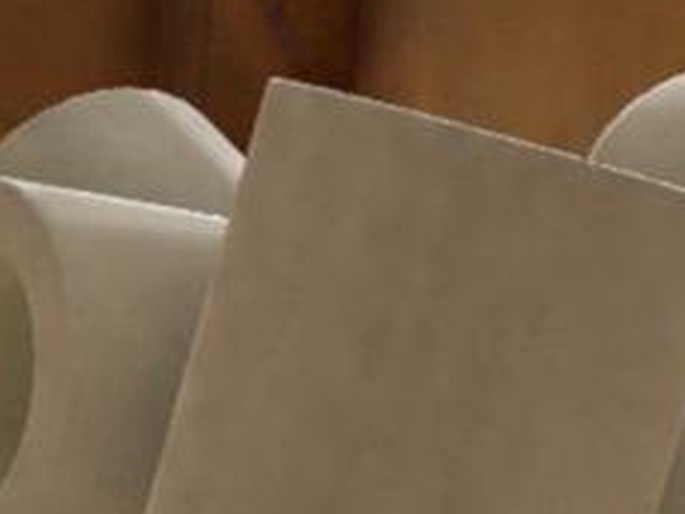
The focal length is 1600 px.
Next, the distance between the point at [91, 482] and the point at [668, 416]. Report lengths in meters. A rough figure will do. Tell me briefly.
Roughly 0.04 m.
Please identify which of the point at [91, 482] and the point at [602, 315] is nearest the camera. Tell me briefly.
Going with the point at [602, 315].
What's the spatial distance between the point at [474, 381] and the point at [330, 106]? Report lengths in meters. A rough figure will do. Tell me briefly.
I'd say 0.02 m.
The point at [659, 336] and the point at [372, 273]: distance? Report lengths in meters. A rough figure will do. Tell me briefly.
I'd say 0.02 m.
Camera distance of the point at [330, 106]? Report lengths in meters. A rough figure will do. Tell me briefly.
Its depth is about 0.10 m.
The point at [659, 336] closer than 0.17 m to the lens?
yes
From the camera, how far is the point at [372, 273]? Report lengths in meters. A rough figure will do. Tell me briefly.
Close to 0.09 m.
